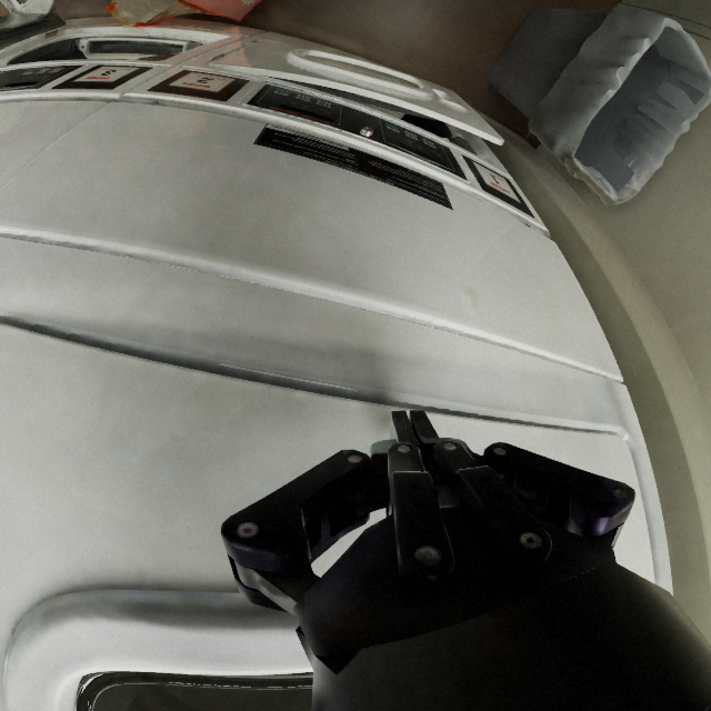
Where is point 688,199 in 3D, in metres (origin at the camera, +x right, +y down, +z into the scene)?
(0.912, -0.428, 0.581)

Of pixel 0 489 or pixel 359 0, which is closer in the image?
pixel 0 489

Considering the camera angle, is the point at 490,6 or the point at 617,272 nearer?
the point at 617,272

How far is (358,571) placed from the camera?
0.230 ft

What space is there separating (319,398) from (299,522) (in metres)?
0.10

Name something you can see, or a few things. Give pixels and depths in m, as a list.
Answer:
- dryer door [300, 71]: 0.482 m

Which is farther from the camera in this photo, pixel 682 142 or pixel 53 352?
pixel 682 142

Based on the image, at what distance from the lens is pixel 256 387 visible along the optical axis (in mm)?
168

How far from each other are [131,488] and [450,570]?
12.7cm

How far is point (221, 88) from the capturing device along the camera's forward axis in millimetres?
372

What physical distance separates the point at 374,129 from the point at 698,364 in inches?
34.71

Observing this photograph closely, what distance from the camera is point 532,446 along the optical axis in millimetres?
221

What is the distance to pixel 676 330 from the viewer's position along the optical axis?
24.83 inches

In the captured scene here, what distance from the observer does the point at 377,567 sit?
7.1 centimetres

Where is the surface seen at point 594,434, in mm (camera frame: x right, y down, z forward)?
(217, 72, 261)

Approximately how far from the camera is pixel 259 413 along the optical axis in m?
0.16

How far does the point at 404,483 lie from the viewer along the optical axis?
0.10 meters

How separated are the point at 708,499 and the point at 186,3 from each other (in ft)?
5.48
